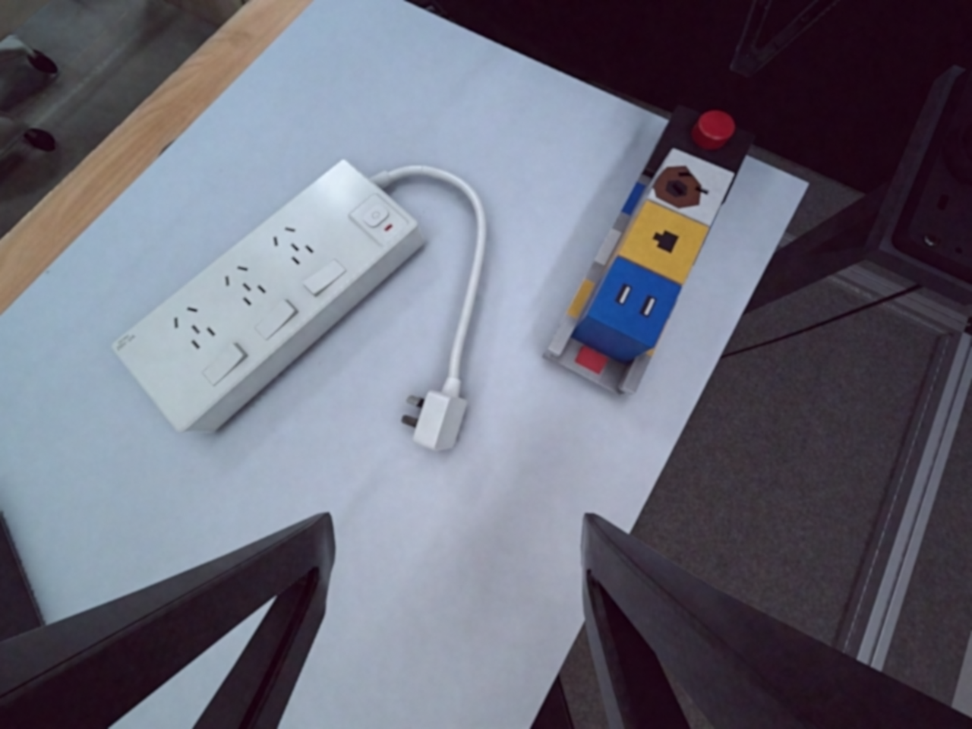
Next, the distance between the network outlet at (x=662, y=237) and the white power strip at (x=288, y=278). I get 257 mm.
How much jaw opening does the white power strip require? Approximately 91 mm.
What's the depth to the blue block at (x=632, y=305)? The camera is 184 mm from the blue block at (x=632, y=305).
